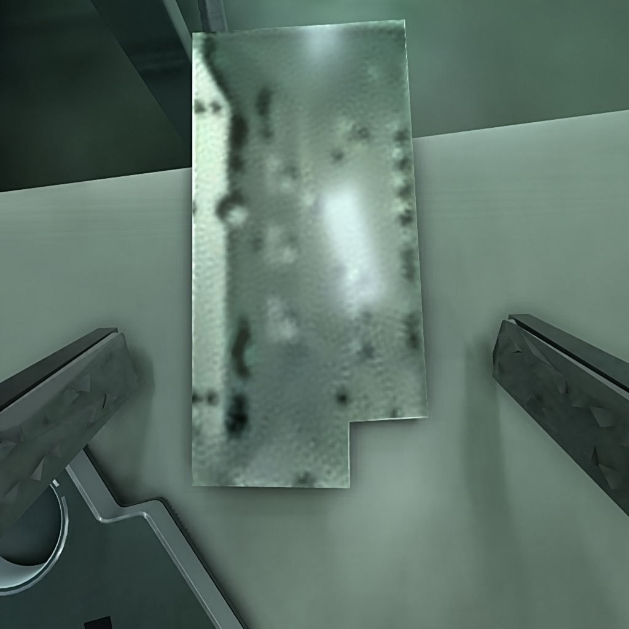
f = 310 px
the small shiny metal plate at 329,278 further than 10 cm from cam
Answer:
no
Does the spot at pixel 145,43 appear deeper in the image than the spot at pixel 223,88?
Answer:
yes
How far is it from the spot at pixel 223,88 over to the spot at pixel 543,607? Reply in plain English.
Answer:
I get 15.9 cm.
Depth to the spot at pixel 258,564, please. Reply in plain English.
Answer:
Maybe 7.9 cm.
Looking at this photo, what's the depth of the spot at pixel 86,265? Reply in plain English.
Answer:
Roughly 8.9 cm from the viewpoint.
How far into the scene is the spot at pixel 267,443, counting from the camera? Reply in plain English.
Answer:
The camera is 7.5 cm from the spot at pixel 267,443.
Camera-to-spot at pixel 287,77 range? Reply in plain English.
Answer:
8.6 cm or so.
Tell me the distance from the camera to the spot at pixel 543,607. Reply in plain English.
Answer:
The depth is 7.7 cm.
